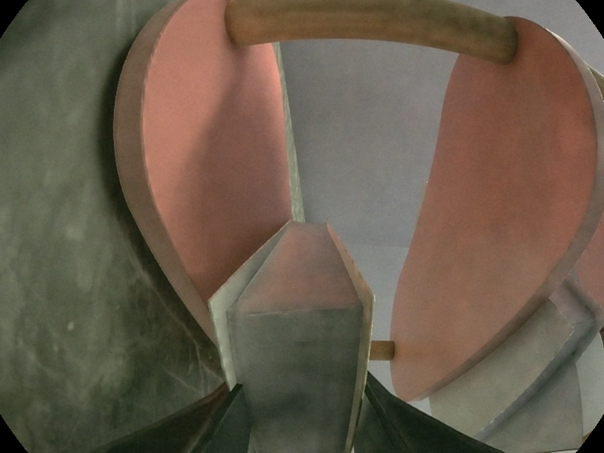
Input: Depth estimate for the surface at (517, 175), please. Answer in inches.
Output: 3.5
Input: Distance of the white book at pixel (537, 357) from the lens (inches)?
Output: 2.7
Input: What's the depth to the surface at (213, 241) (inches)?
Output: 4.4
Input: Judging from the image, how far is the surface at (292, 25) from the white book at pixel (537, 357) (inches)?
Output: 7.9
